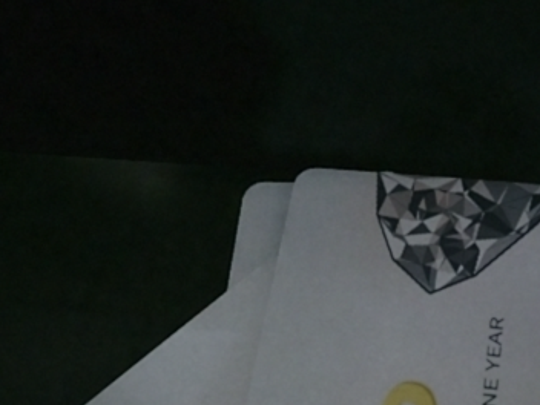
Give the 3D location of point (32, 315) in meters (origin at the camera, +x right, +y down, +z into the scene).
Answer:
(-0.037, 0.018, 0.173)

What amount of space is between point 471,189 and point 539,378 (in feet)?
0.10

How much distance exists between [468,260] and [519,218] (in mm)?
10

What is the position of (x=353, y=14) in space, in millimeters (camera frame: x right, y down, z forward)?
(11, -25, 143)

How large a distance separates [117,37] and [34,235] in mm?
41

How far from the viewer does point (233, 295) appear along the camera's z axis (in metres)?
0.17

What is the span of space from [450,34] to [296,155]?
4.0cm

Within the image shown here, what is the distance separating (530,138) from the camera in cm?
15.8

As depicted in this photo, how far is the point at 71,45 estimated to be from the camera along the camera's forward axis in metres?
0.16

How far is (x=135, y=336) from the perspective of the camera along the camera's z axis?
0.17m

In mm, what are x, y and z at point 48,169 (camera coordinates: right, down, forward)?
(-38, -6, 187)

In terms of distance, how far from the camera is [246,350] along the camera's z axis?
16.0 centimetres

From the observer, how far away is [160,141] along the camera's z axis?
17.8cm

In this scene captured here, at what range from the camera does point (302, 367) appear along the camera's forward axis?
0.15 metres

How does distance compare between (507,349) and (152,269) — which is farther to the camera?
(152,269)

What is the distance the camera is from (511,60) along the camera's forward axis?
144mm

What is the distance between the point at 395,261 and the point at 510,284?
1.7 centimetres

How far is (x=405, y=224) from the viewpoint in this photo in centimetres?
16.5
